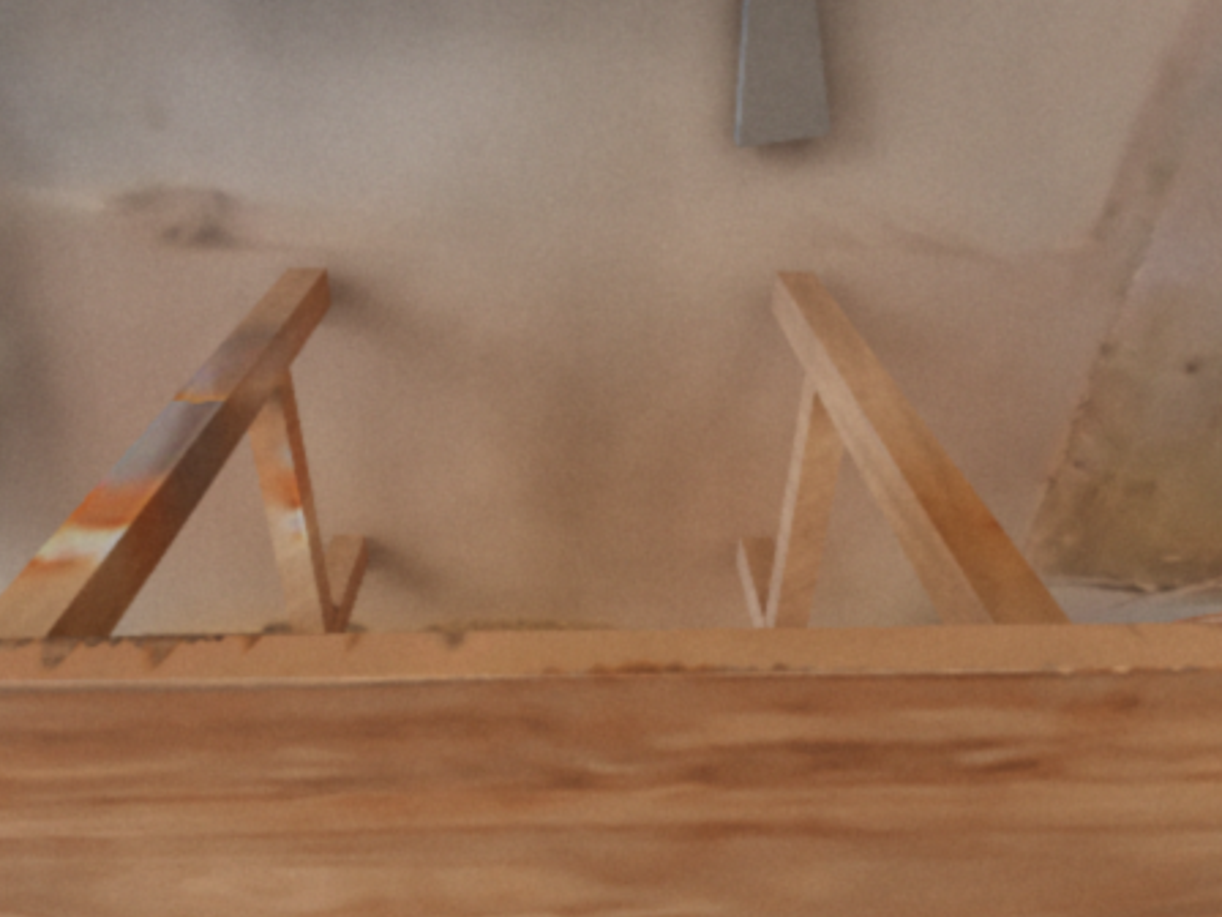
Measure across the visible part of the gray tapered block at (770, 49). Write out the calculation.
Real size ≈ 7.3 cm
Endpoints: (739, 53), (820, 44)
Apparent size = √((820 - 739)² + (53 - 44)²) = 81 px
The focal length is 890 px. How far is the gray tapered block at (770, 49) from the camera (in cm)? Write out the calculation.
Depth = focal length × real size / apparent size = 890 × 7.3 / 81 = 80.2 cm
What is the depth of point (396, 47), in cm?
83.1
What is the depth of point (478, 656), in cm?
17.5
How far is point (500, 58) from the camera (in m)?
0.836
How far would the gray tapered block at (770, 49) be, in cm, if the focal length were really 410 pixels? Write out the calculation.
Depth = focal length × real size / apparent size = 410 × 7.3 / 81 = 37.0 cm
